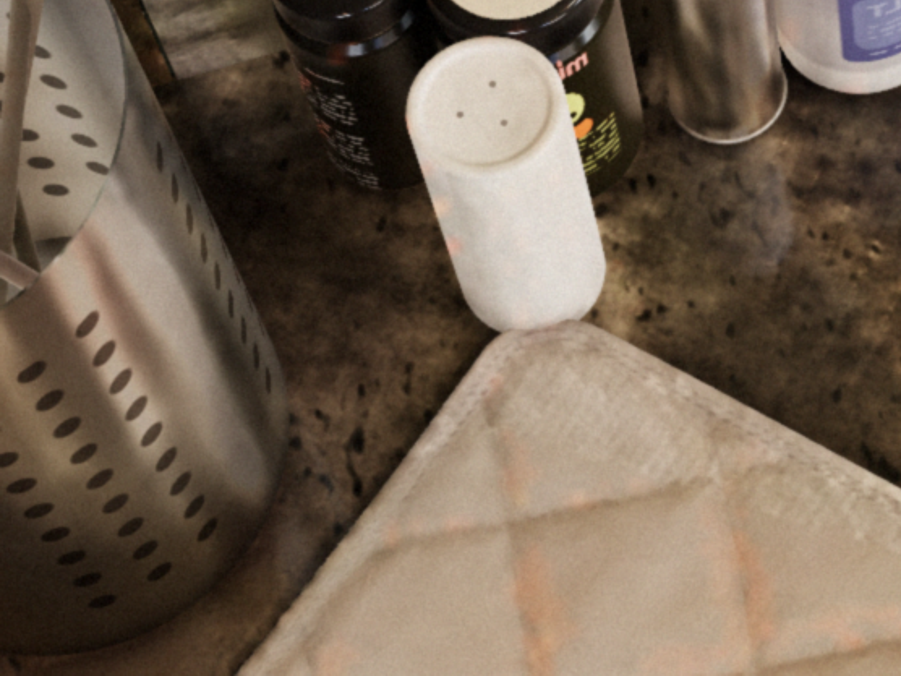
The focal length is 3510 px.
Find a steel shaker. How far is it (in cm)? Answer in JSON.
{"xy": [728, 13], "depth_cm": 82.8}
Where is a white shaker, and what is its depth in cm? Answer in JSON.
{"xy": [504, 128], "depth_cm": 79.4}
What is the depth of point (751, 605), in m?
0.829
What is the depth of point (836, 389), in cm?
85.8
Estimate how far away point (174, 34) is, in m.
0.891
